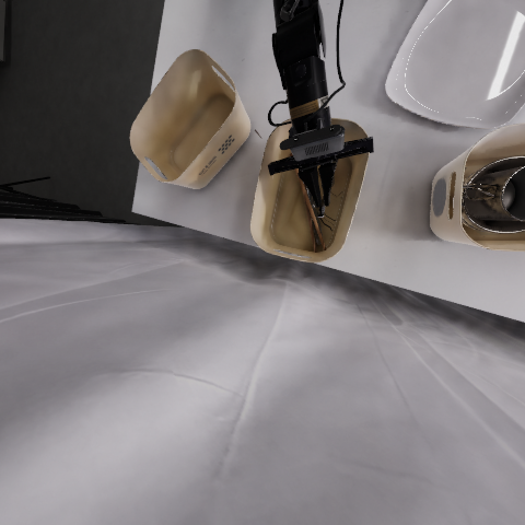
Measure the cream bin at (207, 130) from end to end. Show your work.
True size ≈ 25.8 cm
Edges: (148, 171), (230, 77)
Size in pixels = √((230 - 148)² + (171 - 77)²) = 125 px
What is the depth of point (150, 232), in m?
0.857
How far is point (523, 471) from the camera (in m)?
0.183
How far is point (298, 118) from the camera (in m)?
0.358
